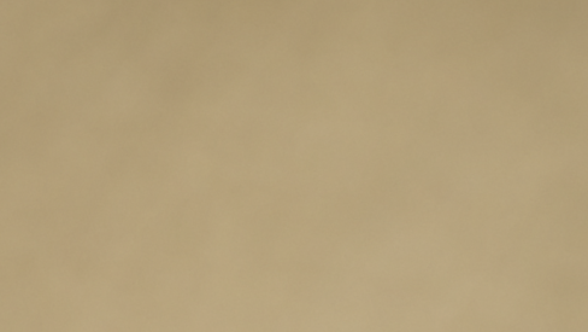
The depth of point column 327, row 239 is 154 mm.
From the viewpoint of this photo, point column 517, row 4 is 160 mm away.
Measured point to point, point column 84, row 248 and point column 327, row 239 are 32 mm apart.
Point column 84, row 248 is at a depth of 156 mm.
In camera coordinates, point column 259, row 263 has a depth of 154 mm.
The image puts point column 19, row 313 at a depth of 155 mm.
